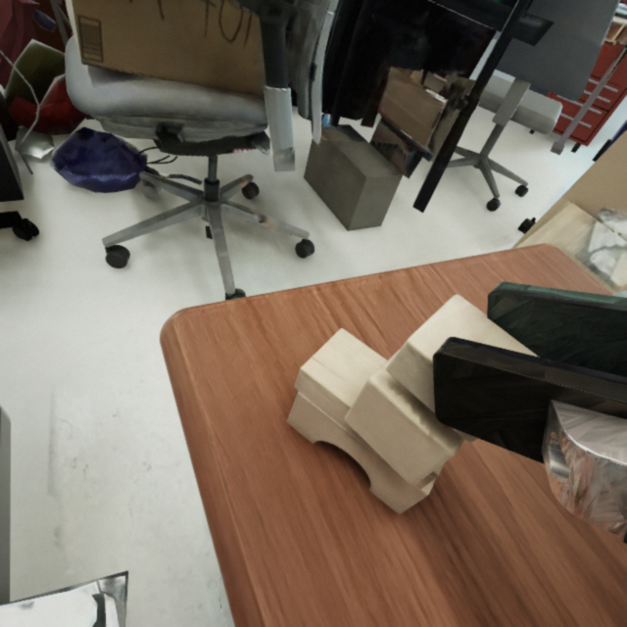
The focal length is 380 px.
### Give me the range from the camera to the cardboard sheet at (607, 170).
about 32.9 cm

### Give me the range from the camera to the spot at (591, 535).
about 17.0 cm

### Give me the range from the camera to the grey chair at (178, 129).
about 79.1 cm

### Give me the range from the camera to the dark grey box at (372, 178).
about 143.2 cm

### Give me the range from the camera to the black chair at (23, 225).
about 114.4 cm

